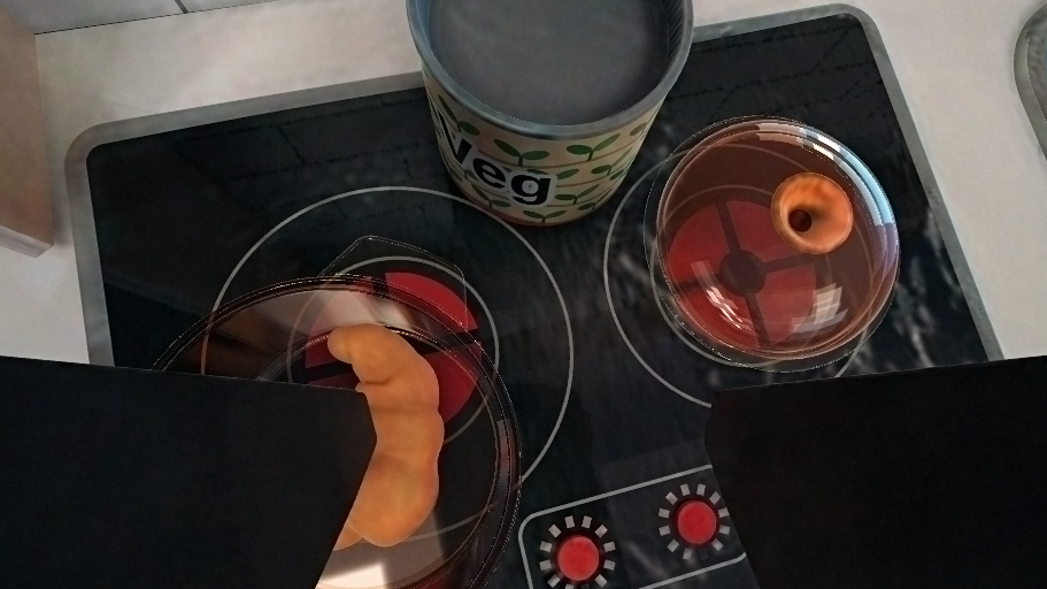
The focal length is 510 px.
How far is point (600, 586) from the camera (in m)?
0.148
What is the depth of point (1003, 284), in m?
0.181
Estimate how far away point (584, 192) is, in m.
0.145
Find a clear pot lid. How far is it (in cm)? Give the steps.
Location: (794, 264)
Edge pixels: (643, 243), (899, 243)
Span in the image = 899 − 643 = 256 px
Real span ≈ 8.0 cm
Distance = focal length × real span ÷ span in the image = 510 × 8.0 ÷ 256 = 15.9 cm
